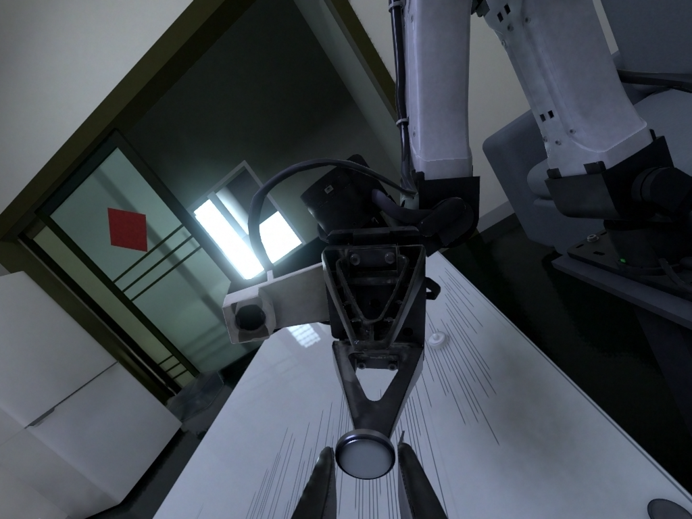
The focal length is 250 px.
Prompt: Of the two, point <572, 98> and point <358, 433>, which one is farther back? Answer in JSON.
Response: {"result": "point <572, 98>"}

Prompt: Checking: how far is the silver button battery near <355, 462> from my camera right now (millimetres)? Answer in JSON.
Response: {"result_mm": 82}

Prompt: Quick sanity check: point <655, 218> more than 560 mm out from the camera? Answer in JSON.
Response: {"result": false}

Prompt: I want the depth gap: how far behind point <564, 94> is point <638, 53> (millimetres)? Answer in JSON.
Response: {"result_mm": 549}

